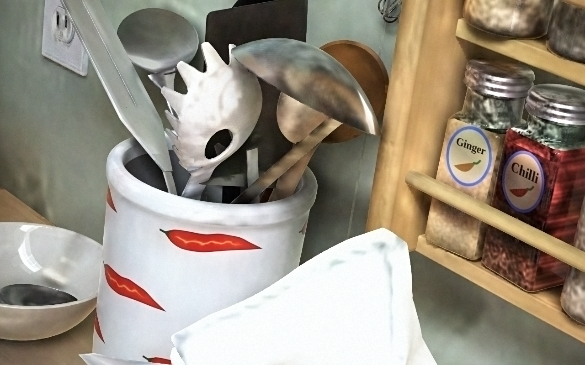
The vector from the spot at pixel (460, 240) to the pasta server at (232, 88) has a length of 6.1 inches.
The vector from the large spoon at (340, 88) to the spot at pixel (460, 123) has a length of 2.9 inches.
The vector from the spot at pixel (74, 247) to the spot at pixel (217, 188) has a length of 6.0 inches.
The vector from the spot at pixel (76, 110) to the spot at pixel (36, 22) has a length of 3.6 inches.
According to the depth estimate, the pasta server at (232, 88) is 31.0 inches from the camera.
